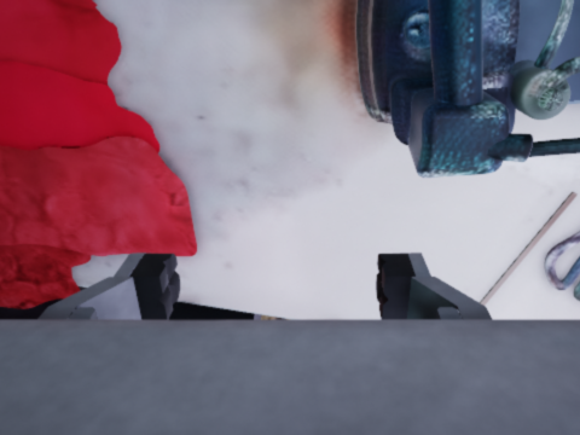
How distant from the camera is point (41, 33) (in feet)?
1.286

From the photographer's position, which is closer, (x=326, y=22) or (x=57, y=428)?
(x=57, y=428)

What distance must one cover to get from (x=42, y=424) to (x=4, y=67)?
408 mm

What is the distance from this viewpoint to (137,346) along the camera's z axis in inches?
4.07

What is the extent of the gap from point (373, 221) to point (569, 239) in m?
0.195

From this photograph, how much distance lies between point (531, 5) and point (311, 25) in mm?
174

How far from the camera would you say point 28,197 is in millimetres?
450

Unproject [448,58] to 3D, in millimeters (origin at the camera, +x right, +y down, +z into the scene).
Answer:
(92, -91, 259)

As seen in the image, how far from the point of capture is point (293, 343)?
4.01 inches

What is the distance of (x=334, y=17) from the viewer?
37.3 cm

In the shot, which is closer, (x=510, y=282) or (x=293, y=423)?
(x=293, y=423)

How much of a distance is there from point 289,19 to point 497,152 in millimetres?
204

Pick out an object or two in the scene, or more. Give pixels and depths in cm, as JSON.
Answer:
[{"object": "thin pinkish-brown strip", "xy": [557, 214], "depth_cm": 43.1}, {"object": "dark cord", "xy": [541, 149], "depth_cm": 26.9}]

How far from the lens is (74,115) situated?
418 mm

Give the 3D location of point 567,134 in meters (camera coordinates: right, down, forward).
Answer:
(0.250, -0.075, 0.400)

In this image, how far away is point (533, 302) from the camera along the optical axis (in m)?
0.479

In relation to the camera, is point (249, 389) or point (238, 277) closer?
point (249, 389)

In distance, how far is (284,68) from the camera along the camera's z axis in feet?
1.288
